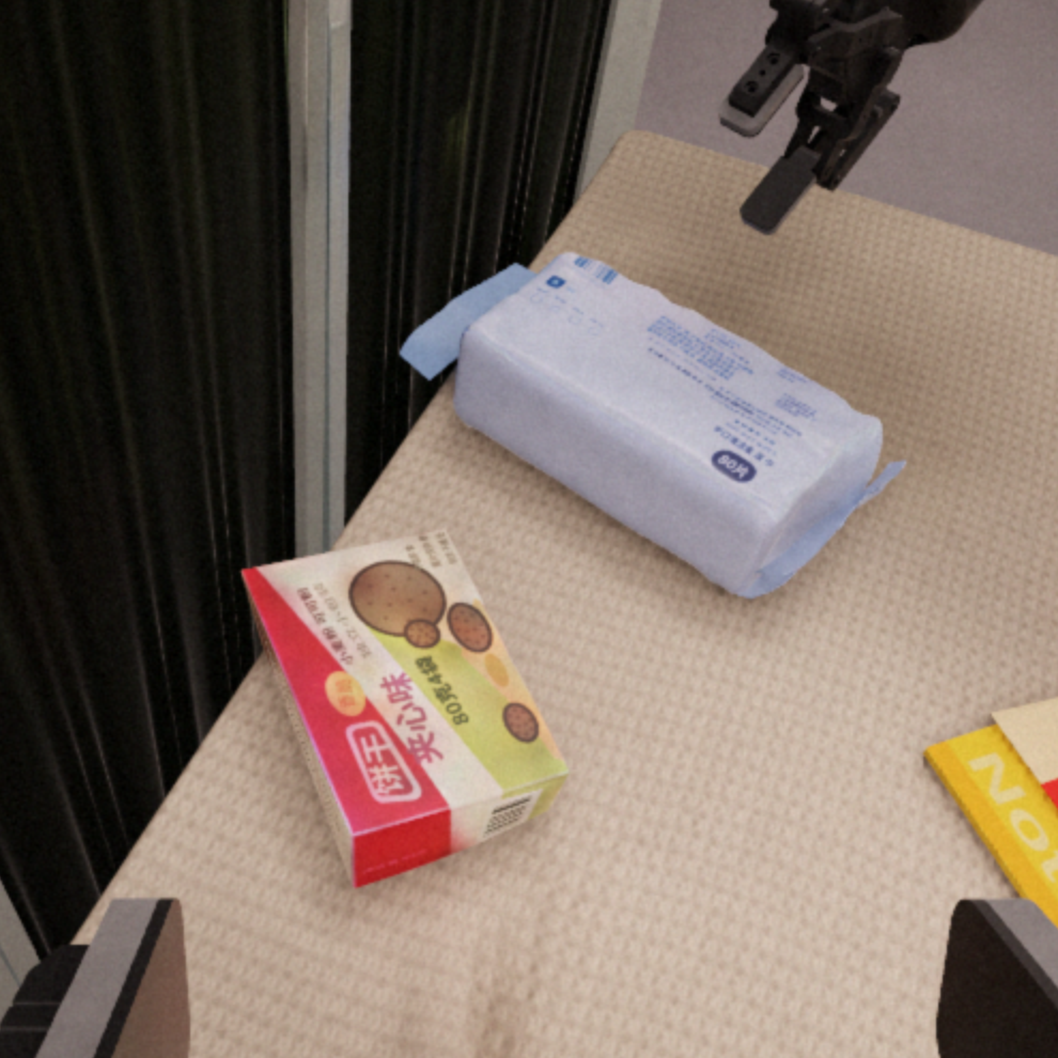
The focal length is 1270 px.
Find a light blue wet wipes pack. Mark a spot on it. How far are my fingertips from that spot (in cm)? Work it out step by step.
Where the fingertips would meet: pixel (560, 942), depth: about 14.8 cm
Light blue wet wipes pack: pixel (529, 372), depth: about 65.9 cm
Ahead = object depth - fingertip depth = 65.9 - 14.8 = 51.1 cm
Right of the fingertips: about 3.5 cm
Down from the fingertips: about -18.1 cm
Distance = sqrt(ahead^2 + right^2 + down^2) = sqrt(51.1^2 + 3.5^2 + (-18.1)^2) = 54.3 cm
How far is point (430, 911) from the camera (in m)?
0.55
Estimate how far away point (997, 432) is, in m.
0.75
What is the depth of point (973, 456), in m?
0.74
